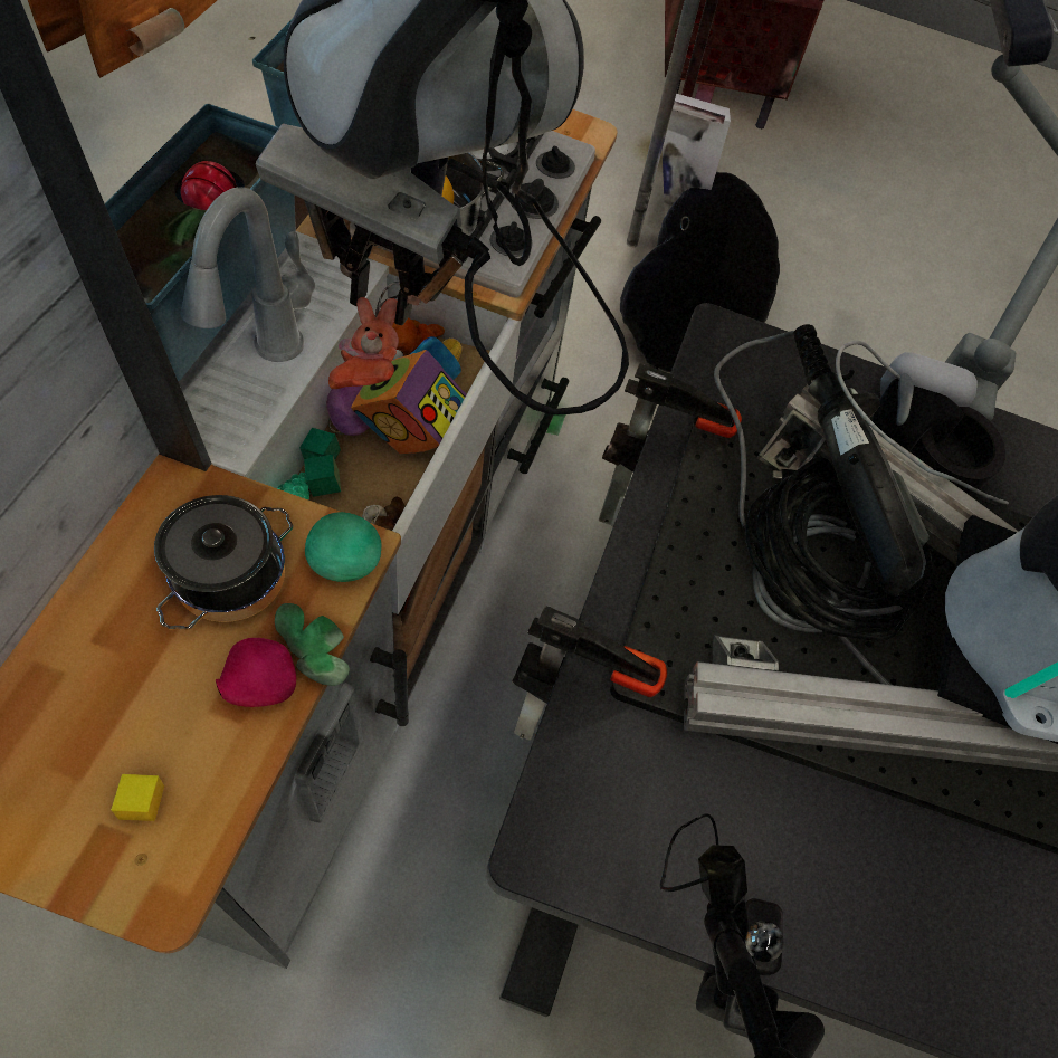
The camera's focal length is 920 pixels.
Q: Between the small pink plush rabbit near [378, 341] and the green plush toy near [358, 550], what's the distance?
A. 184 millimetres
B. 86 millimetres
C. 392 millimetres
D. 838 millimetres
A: A. 184 millimetres
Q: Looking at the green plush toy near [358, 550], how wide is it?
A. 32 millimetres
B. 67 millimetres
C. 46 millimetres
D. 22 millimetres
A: B. 67 millimetres
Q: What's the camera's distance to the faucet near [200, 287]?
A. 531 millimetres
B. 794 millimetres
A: B. 794 millimetres
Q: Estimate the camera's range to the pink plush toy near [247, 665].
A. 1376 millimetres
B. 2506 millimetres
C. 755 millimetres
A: C. 755 millimetres
